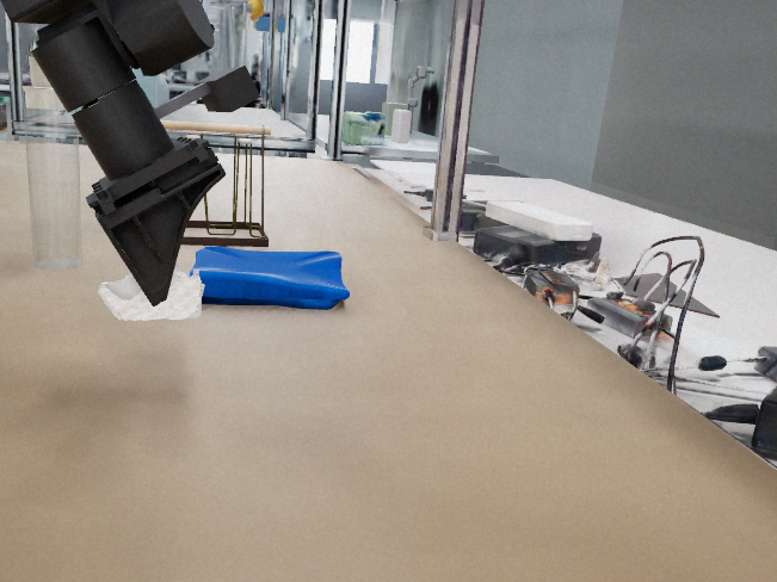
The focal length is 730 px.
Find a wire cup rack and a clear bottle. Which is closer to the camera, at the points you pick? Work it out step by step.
Wire cup rack: pixel (222, 128), depth ≈ 112.1 cm
Clear bottle: pixel (61, 246), depth ≈ 89.5 cm
Depths: 89.5 < 112.1
Closer to the camera: clear bottle
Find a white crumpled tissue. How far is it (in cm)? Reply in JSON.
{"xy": [128, 291], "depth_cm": 58.1}
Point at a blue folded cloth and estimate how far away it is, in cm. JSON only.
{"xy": [242, 283], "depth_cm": 81.8}
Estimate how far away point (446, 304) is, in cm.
90.4
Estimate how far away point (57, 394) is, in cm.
57.9
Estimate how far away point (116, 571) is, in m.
0.382
